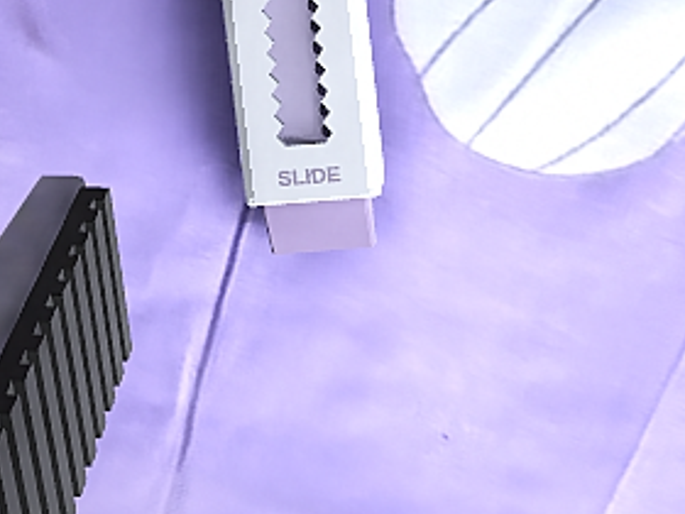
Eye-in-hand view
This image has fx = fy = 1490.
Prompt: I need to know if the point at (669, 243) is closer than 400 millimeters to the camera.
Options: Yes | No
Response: Yes

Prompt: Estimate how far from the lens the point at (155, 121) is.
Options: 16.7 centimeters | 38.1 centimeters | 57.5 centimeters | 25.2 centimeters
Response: 25.2 centimeters

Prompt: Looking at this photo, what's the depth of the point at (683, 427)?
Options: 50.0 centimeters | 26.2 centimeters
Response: 26.2 centimeters

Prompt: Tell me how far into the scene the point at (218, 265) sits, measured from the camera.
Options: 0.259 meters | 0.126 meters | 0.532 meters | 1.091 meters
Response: 0.259 meters

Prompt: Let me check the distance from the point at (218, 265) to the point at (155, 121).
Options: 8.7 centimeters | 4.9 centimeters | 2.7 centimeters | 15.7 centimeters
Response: 2.7 centimeters

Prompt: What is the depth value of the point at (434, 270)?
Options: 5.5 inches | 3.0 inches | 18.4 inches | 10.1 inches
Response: 10.1 inches

